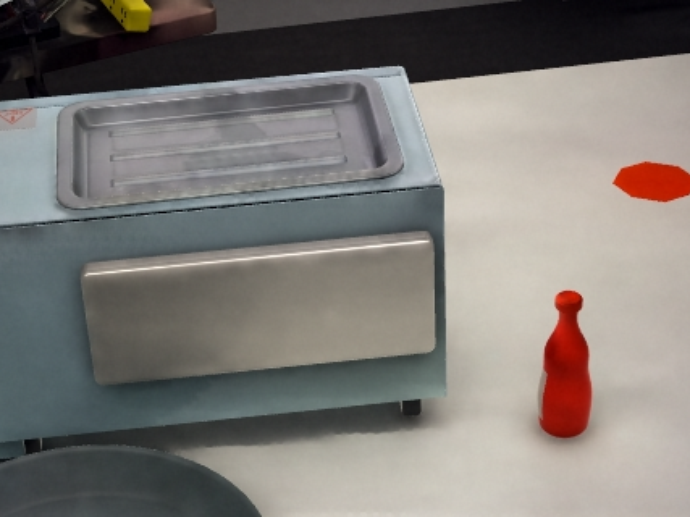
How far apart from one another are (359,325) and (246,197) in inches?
4.69

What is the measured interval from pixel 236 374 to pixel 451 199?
38.0 centimetres

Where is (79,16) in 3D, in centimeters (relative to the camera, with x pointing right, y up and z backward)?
(-27.8, 25.3, -185.2)

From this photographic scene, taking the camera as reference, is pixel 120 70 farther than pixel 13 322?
Yes

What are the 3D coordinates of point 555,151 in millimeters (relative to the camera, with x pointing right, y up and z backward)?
(189, 97, -1594)

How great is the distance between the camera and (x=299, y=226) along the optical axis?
1158mm

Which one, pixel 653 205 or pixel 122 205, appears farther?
pixel 653 205

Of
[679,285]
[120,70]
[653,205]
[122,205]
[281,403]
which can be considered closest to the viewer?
[122,205]

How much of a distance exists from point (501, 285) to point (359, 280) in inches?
10.83

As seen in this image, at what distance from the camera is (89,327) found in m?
1.166

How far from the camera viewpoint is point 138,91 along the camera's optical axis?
4.211 feet

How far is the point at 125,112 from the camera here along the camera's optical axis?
1258mm

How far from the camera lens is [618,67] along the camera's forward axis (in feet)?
5.665

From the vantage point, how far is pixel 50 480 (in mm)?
1214

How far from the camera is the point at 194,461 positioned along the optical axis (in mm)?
1247

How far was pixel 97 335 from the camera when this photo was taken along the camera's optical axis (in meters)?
1.168

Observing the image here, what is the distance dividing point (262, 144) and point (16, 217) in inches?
7.22

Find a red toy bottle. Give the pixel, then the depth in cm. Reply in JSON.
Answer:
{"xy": [566, 378], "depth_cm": 122.5}
